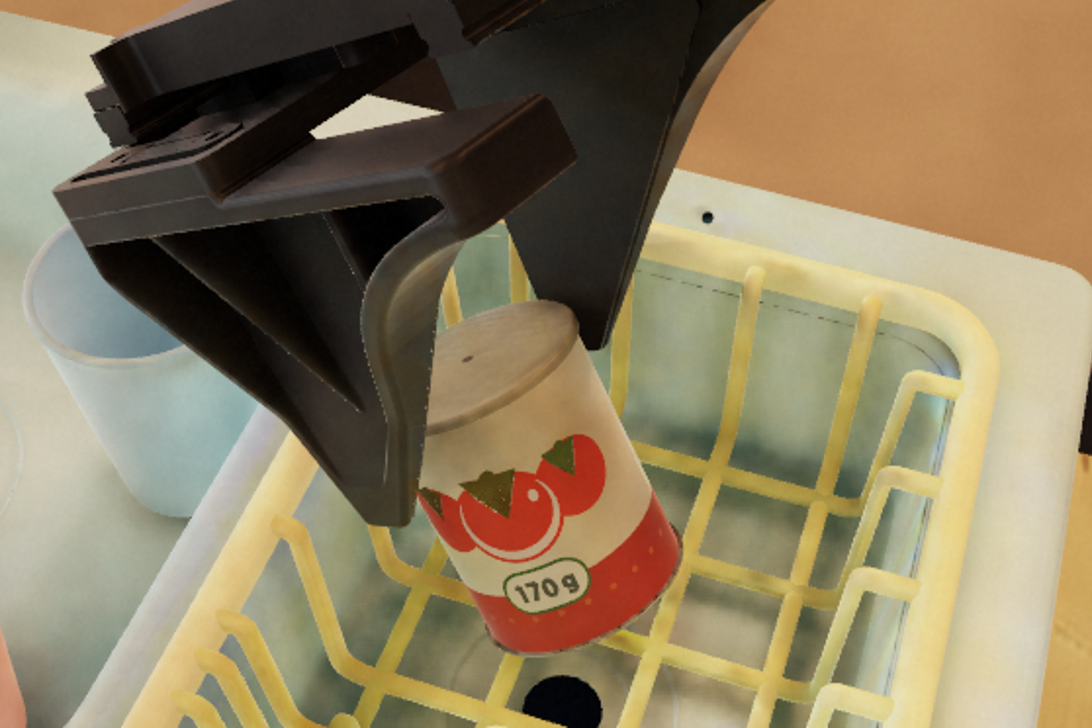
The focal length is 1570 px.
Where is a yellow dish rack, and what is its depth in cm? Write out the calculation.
Location: (965, 447)
Edges: (777, 698), (825, 264)
Size in pixels = √((825 - 777)² + (698 - 264)²) = 437 px
Real size ≈ 9.3 cm
Depth = focal length × real size / size in pixels = 1570 × 9.3 / 437 = 33.4 cm
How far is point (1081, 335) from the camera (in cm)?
33.9
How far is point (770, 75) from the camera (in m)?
0.590
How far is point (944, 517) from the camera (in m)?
0.300
